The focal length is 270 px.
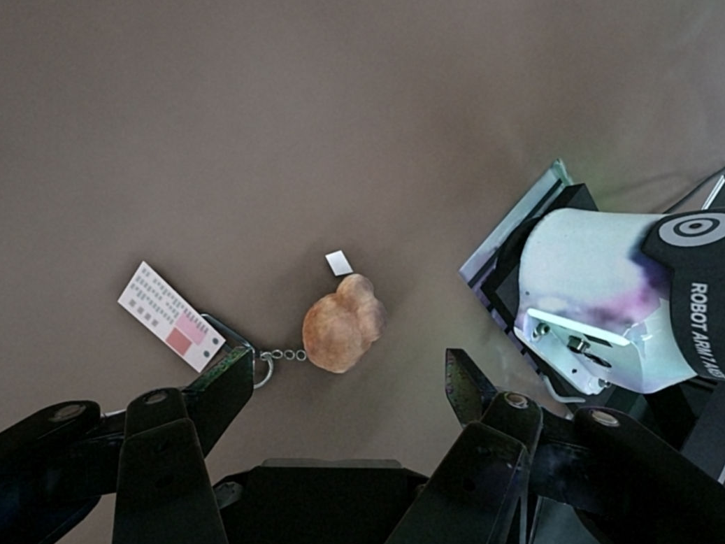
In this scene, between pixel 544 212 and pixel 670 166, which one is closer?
pixel 544 212

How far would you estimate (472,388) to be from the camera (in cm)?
9.1

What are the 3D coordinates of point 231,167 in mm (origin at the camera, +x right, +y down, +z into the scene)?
(-97, -80, 196)

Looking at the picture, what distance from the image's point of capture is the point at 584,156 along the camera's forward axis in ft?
1.050

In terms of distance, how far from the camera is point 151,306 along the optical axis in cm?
18.3

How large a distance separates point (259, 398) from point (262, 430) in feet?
0.091

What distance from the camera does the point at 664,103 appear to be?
36.4 cm

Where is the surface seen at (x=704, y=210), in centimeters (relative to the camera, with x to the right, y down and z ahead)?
(24.5, -4.5, 18.3)

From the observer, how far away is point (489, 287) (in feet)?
0.890

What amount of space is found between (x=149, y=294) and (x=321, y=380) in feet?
0.477

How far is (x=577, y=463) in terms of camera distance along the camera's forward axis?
0.067m

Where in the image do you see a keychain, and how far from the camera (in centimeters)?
(185,338), 19.3 centimeters

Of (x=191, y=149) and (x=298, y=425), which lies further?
(x=298, y=425)

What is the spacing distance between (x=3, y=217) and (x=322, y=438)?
0.267 meters

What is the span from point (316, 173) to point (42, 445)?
19.9 centimetres

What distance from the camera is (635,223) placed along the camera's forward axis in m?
0.210

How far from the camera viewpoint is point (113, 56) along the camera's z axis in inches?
6.55

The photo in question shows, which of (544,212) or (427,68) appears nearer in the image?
(427,68)
